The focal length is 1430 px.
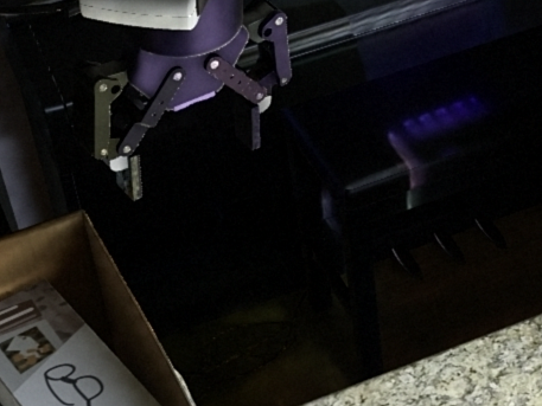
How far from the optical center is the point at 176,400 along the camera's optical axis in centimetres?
90.3

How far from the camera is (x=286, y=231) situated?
271.5 centimetres

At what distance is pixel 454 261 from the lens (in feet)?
8.695

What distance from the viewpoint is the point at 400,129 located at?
2261mm

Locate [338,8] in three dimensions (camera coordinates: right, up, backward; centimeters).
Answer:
(9.8, 28.1, -206.1)

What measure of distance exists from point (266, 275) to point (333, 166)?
46.3 cm

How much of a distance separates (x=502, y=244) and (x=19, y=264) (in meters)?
1.757

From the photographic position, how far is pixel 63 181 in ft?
7.157

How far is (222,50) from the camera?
89.2 centimetres

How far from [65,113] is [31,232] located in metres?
0.982

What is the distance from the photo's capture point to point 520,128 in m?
2.235

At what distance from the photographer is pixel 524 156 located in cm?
228.1

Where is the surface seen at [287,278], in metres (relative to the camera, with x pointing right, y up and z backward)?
(0.031, -0.139, -2.639)

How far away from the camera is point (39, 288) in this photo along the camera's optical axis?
101.7cm

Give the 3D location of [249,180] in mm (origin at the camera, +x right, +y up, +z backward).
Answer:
(-39, 41, -2608)

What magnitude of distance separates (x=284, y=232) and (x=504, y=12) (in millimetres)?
742
